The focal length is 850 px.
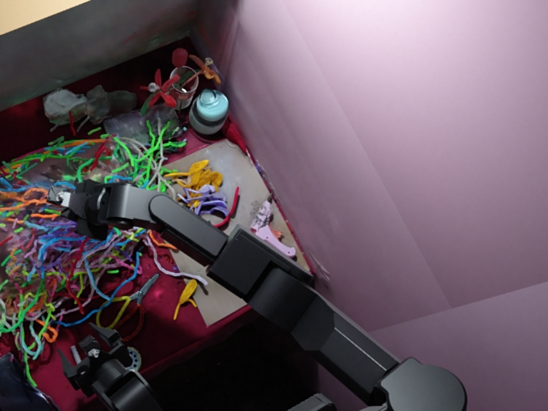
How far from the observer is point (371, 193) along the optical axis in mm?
1458

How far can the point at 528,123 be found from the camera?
3.284 ft

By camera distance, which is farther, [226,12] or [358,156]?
[226,12]

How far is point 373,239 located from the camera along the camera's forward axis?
1532 mm

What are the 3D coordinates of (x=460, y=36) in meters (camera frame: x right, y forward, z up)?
(0.229, 1.044, 0.208)

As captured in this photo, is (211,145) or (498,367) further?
(211,145)

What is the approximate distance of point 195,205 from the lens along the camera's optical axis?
5.961 feet

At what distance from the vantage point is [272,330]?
2.412 meters

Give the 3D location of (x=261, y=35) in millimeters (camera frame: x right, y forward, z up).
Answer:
(-23, 1579, 316)

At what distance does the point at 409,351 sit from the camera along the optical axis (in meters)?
1.610

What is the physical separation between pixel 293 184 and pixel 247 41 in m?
0.311

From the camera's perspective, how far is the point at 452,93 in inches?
43.83

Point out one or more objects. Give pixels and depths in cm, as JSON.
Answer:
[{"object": "artificial flowers", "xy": [180, 56], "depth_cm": 170.4}]

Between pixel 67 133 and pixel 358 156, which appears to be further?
pixel 67 133

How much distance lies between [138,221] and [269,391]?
96.9 cm

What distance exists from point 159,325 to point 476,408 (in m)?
0.674

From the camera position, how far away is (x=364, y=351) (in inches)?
53.69

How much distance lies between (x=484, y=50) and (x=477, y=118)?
0.103 metres
